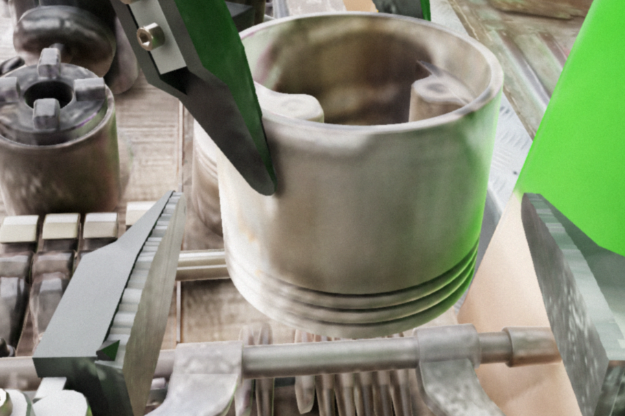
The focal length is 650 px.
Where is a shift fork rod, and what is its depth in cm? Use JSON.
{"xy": [450, 361], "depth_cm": 28.2}
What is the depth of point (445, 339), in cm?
28.4
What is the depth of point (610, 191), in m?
0.269
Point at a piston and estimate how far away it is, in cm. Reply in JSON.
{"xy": [347, 171], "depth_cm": 14.2}
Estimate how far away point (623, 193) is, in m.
0.261
